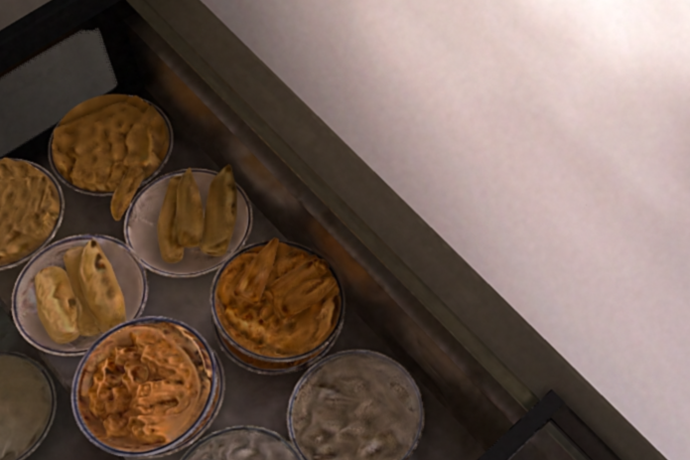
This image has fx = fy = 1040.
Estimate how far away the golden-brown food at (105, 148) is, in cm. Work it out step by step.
Physical size ~ 12.7 cm
Endpoints: (78, 187), (142, 99)
Apparent size = sqrt((142 - 78)**2 + (187 - 99)**2) = 109 px
Distance = focal length * physical size / apparent size = 1040 * 12.7 / 109 = 121.2 cm
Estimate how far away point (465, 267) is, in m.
0.99
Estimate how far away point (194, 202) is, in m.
1.14
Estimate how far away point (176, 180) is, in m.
1.17
